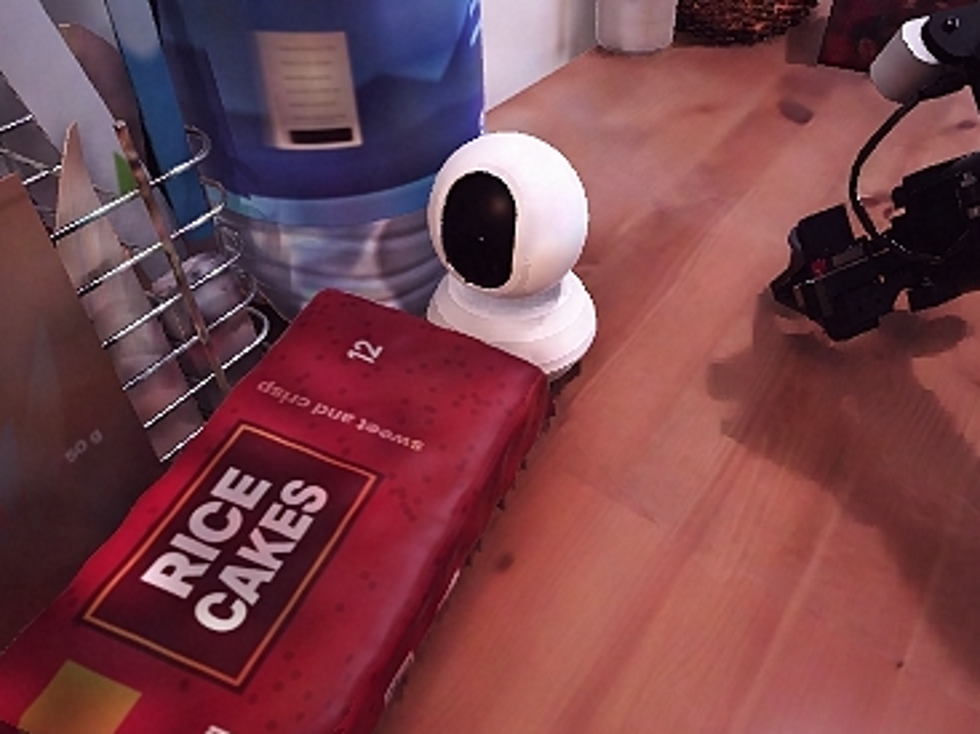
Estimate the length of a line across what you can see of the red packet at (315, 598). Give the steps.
True span ≈ 12.1 cm
Endpoints: (139, 499), (416, 655)
Span in the image = √((416 − 139)² + (655 − 499)²) = 318 px
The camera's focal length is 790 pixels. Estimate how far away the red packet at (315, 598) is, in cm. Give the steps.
Distance from the camera = focal length × true span / span in the image = 790 × 12.1 / 318 = 30.1 cm
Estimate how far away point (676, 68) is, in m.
0.678
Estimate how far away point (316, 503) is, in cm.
29.9
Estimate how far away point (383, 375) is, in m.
0.338
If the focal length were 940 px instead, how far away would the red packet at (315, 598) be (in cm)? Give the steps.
Distance from the camera = focal length × true span / span in the image = 940 × 12.1 / 318 = 35.8 cm
